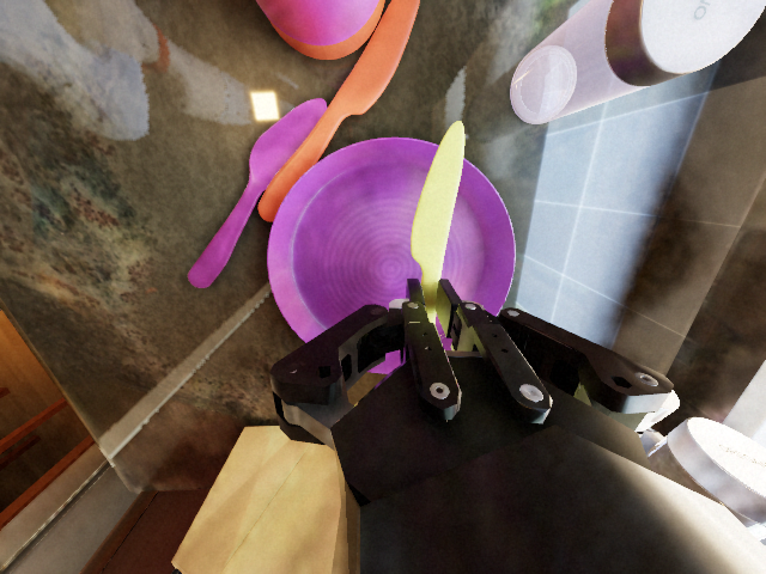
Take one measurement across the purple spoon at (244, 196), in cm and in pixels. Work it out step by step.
Real span: about 16.5 cm
Edges: (189, 282), (306, 101)
Span in pixels = sqrt((306 - 189)^2 + (282 - 101)^2) = 216 px
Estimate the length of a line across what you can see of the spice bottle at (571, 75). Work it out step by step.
Real span: about 4.4 cm
Edges: (553, 31), (585, 108)
Span in pixels = sqrt((585 - 553)^2 + (108 - 31)^2) = 83 px
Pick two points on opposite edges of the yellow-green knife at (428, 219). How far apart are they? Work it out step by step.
Real span: about 2.2 cm
Edges: (414, 217), (450, 223)
Span in pixels = sqrt((450 - 414)^2 + (223 - 217)^2) = 36 px
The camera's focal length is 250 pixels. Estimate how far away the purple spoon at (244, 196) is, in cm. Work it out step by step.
Distance = focal length * real span / span in pixels = 250 * 16.5 / 216 = 19.1 cm
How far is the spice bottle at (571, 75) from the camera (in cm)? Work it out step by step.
Distance = focal length * real span / span in pixels = 250 * 4.4 / 83 = 13.3 cm
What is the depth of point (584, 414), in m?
0.073
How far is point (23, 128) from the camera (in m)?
0.171
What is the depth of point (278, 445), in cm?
25.3
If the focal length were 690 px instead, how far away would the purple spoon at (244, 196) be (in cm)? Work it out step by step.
Distance = focal length * real span / span in pixels = 690 * 16.5 / 216 = 52.7 cm
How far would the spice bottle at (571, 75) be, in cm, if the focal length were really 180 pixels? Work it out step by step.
Distance = focal length * real span / span in pixels = 180 * 4.4 / 83 = 9.5 cm
